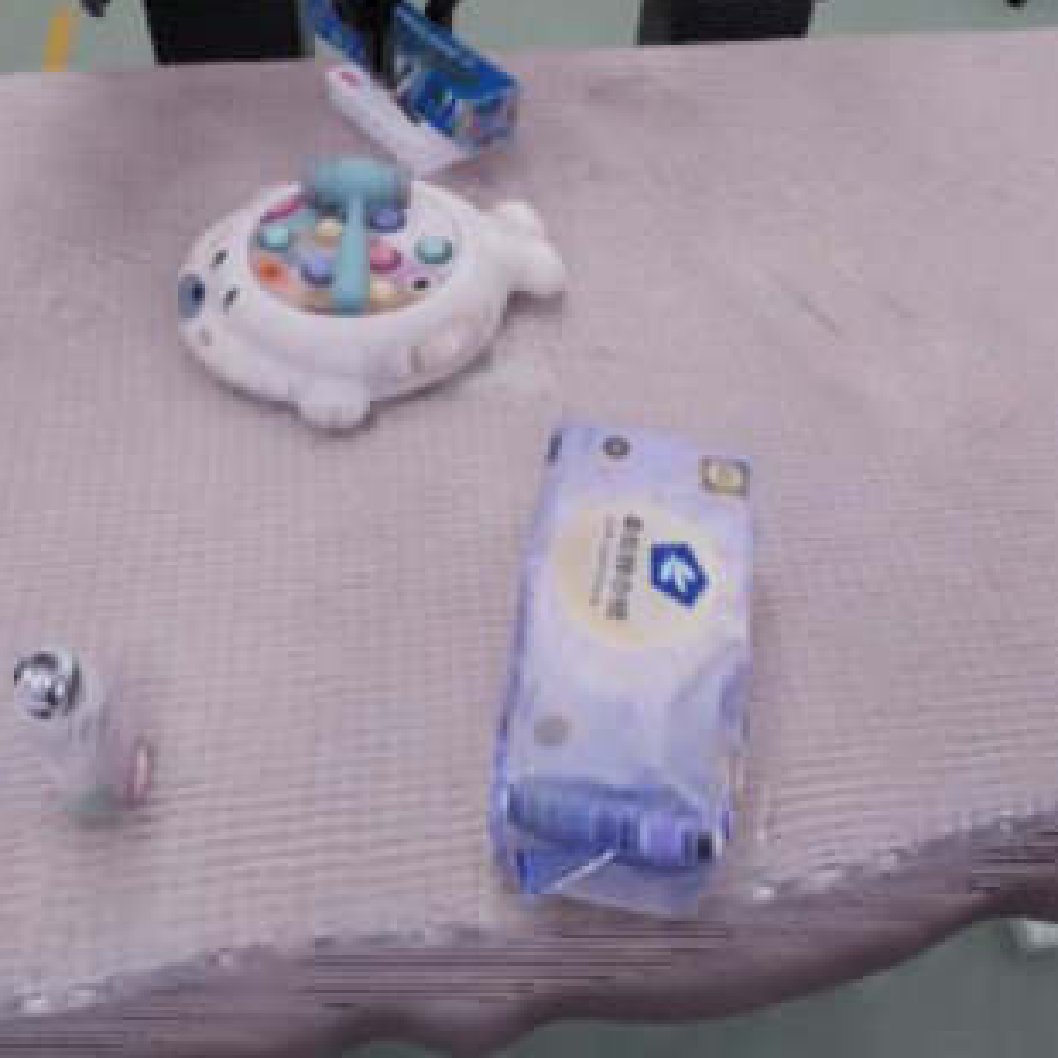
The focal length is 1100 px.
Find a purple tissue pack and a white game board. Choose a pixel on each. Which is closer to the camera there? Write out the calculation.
Purple tissue pack: at (611, 696), depth ≈ 47.1 cm
White game board: at (258, 258), depth ≈ 70.7 cm
Compare the depths: 47.1 < 70.7
Answer: purple tissue pack
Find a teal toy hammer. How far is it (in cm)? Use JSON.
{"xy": [350, 190], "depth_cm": 71.6}
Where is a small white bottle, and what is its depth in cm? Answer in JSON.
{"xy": [114, 768], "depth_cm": 49.4}
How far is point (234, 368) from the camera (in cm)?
68.0
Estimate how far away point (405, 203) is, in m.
0.727
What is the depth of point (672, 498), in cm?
54.6
